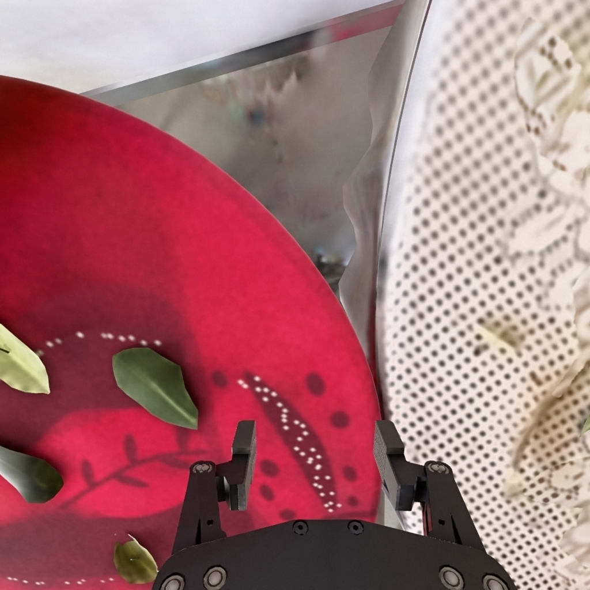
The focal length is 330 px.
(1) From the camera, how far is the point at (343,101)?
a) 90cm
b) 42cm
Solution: a
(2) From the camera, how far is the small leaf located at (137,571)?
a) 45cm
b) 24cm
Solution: b
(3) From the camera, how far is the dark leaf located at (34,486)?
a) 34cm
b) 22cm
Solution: b
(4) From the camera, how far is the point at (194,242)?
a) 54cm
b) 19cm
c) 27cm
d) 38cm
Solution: b
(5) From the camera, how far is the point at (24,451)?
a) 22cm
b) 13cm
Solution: a
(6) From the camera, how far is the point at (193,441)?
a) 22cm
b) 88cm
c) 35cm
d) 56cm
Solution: a
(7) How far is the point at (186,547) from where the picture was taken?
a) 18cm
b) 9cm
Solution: b
